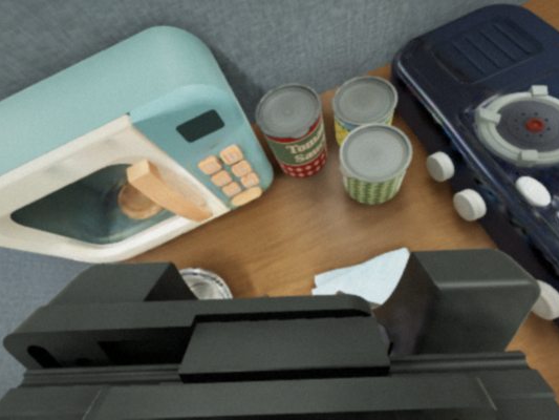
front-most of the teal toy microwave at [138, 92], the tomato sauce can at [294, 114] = teal toy microwave
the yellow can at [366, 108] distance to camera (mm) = 245
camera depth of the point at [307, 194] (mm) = 285
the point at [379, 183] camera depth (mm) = 211
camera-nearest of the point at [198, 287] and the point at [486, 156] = point at [486, 156]
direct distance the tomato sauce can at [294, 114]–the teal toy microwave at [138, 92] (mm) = 123
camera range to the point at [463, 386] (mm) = 28
